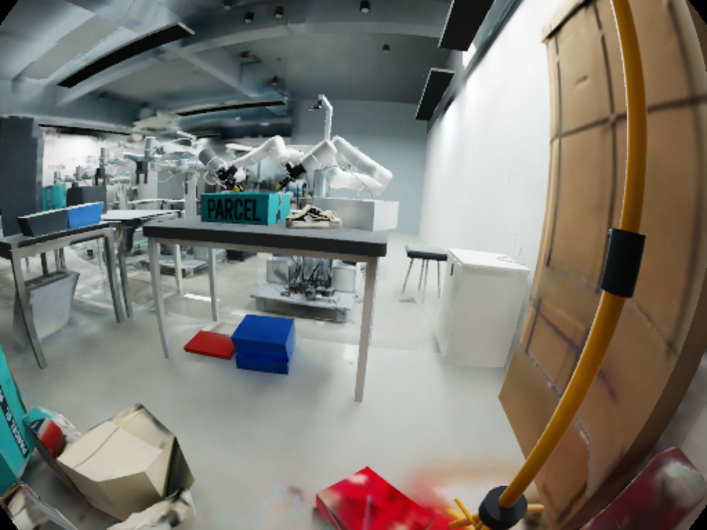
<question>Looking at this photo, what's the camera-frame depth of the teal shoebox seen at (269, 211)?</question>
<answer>4.4 feet</answer>
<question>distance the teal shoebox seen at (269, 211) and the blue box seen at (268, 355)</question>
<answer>2.4 feet</answer>
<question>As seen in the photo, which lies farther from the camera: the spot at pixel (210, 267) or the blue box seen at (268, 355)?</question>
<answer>the spot at pixel (210, 267)</answer>
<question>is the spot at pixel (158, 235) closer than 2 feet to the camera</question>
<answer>nope</answer>
